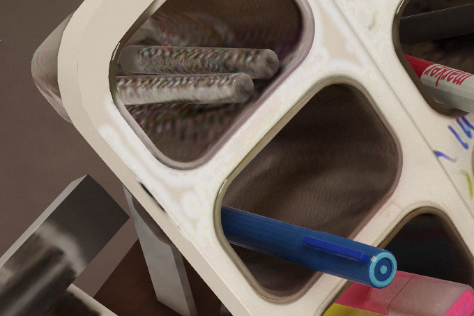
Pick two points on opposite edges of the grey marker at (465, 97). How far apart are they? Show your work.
True size ≈ 1.4 cm
Opposite edges: (462, 110), (473, 74)
Size in the image = √((473 − 462)² + (110 − 74)²) = 38 px
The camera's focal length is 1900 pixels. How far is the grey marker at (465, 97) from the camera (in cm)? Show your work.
Depth = focal length × true size ÷ size in the image = 1900 × 1.4 ÷ 38 = 70.0 cm
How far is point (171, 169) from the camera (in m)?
0.66
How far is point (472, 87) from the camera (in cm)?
72.2
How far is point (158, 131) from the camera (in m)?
0.70
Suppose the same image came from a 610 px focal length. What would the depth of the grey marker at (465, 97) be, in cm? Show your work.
Depth = focal length × true size ÷ size in the image = 610 × 1.4 ÷ 38 = 22.5 cm
